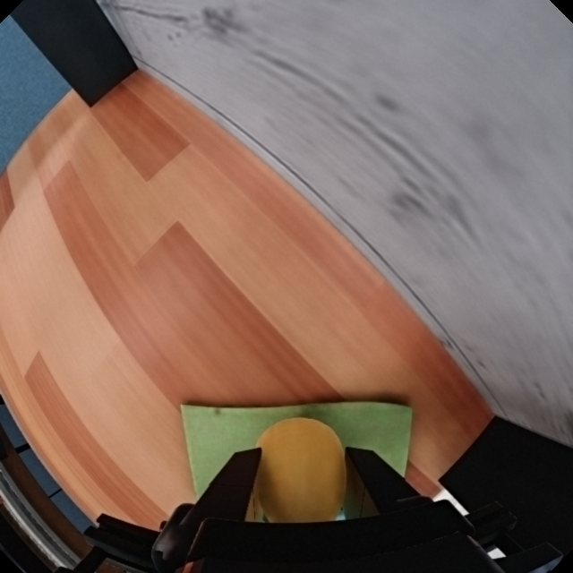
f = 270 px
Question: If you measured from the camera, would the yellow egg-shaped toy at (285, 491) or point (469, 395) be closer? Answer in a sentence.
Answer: In the comparison between the yellow egg-shaped toy at (285, 491) and point (469, 395), the closer to the camera is the yellow egg-shaped toy at (285, 491).

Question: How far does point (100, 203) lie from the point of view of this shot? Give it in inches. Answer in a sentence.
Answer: In this image, the depth of point (100, 203) is roughly 4.9 inches.

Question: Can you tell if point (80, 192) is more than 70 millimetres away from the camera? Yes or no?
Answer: yes

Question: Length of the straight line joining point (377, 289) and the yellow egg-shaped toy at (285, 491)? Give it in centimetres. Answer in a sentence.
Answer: The real-world distance between point (377, 289) and the yellow egg-shaped toy at (285, 491) is approximately 9.1 centimetres.

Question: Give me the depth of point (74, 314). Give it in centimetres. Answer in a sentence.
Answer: Seen from the camera, point (74, 314) lies at a depth of 11.6 centimetres.

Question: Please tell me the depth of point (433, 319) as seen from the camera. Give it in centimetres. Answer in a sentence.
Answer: Point (433, 319) has a depth from the camera of 10.3 centimetres.

